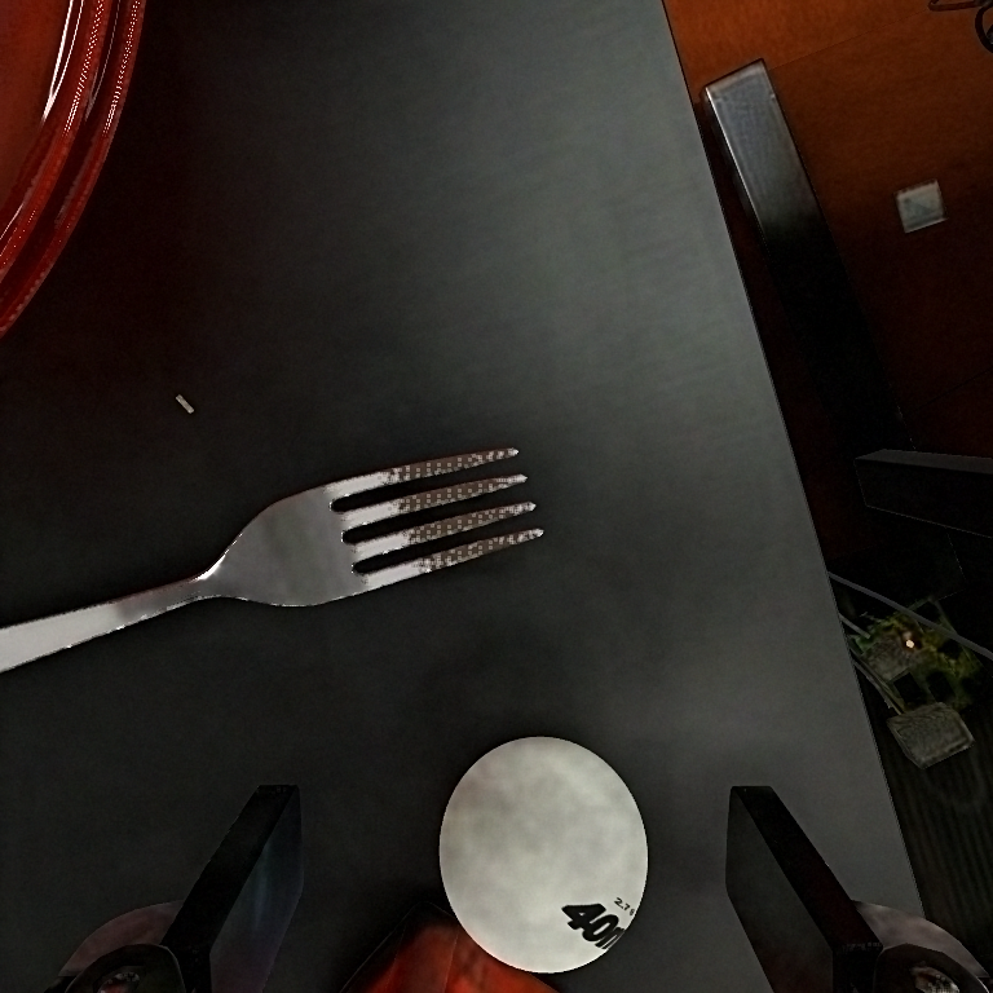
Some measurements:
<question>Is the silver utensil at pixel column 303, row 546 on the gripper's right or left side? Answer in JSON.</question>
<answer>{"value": "left"}</answer>
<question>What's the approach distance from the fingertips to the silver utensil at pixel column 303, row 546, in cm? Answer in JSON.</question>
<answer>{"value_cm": 1.8}</answer>
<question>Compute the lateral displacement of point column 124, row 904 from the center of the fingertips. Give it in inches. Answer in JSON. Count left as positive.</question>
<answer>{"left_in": 3.6}</answer>
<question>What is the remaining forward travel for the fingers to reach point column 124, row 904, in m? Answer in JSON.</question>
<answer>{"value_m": 0.020}</answer>
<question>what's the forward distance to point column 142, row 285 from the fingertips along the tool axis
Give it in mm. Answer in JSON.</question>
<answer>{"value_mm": 23}</answer>
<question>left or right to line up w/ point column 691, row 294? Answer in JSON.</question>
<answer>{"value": "right"}</answer>
